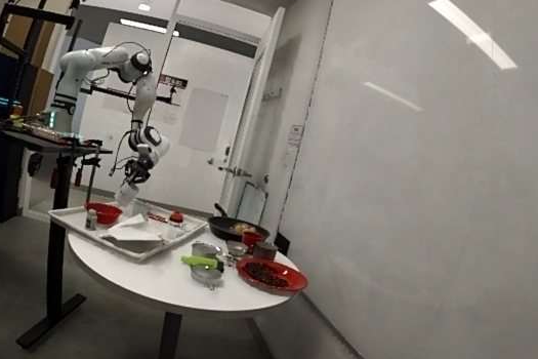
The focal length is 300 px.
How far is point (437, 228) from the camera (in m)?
0.740
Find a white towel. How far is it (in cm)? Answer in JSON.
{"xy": [142, 231], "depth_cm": 96.7}
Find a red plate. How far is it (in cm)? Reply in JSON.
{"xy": [299, 281], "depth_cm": 101.0}
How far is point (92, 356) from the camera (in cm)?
117.3
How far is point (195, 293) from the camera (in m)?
0.773
